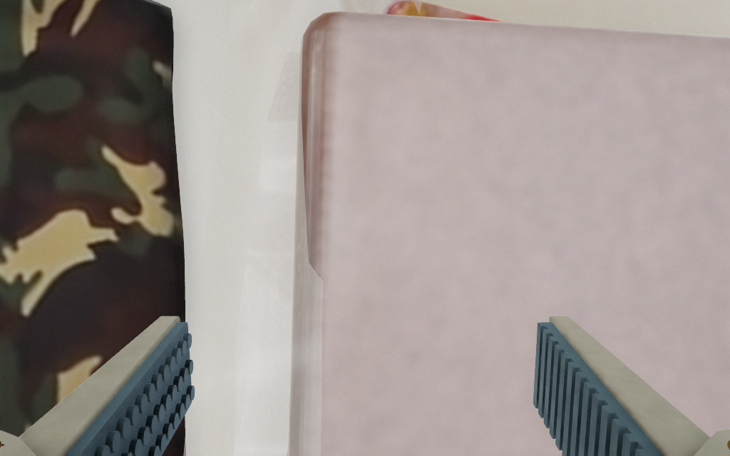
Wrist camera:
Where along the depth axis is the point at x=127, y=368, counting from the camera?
11.0 centimetres.
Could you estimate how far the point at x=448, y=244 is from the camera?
22.3 centimetres.
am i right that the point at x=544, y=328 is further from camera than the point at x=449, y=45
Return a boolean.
False
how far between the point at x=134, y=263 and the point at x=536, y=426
16.5 centimetres.
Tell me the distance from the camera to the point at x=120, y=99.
25.5 centimetres.
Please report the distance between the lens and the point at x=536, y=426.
22.4 centimetres.
